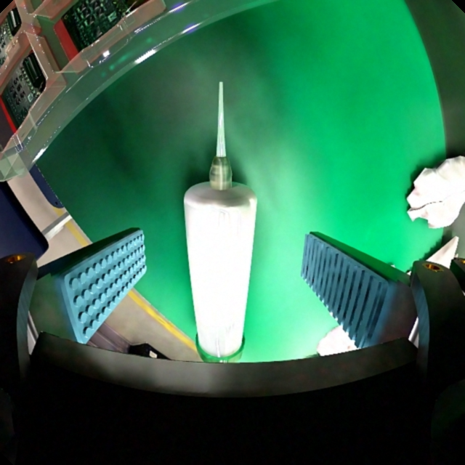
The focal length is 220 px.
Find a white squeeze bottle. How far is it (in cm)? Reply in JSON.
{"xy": [216, 317], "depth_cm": 15.4}
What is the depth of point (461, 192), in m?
0.12
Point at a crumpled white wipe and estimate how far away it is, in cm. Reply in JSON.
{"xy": [442, 192], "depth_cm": 12.2}
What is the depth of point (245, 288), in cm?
15.2
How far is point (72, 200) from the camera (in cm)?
15.0
